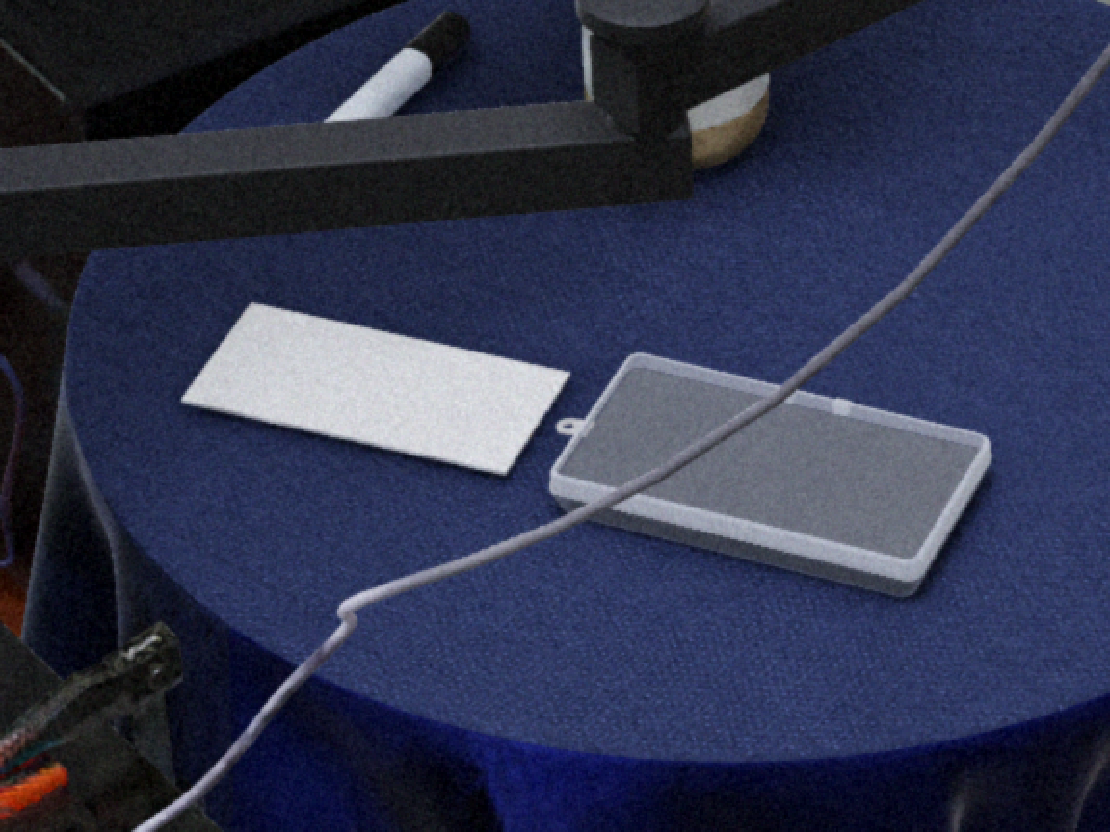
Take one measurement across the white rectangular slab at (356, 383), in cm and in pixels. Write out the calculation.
Actual size: about 15.4 cm
Opposite edges: (214, 352), (539, 424)
Size in pixels = sqrt((539 - 214)^2 + (424 - 352)^2) = 333 px
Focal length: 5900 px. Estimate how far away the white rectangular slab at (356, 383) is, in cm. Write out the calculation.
Distance from the camera = focal length * actual size / size in pixels = 5900 * 15.4 / 333 = 272.9 cm
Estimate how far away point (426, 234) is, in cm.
270.1
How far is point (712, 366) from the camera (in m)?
2.62
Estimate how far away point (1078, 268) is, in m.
2.69
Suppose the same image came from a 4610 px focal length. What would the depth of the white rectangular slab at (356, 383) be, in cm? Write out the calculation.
Distance from the camera = focal length * actual size / size in pixels = 4610 * 15.4 / 333 = 213.2 cm
